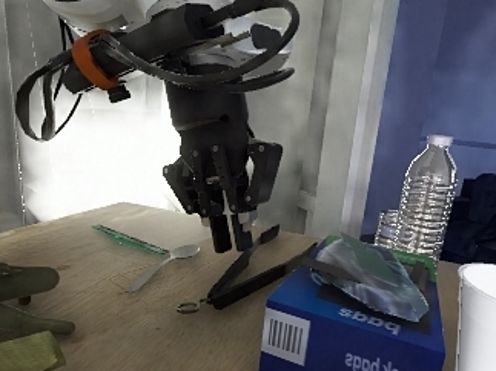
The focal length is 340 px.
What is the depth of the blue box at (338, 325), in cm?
22.7
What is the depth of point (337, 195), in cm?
88.0
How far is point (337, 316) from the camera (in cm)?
24.0
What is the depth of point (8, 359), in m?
0.207
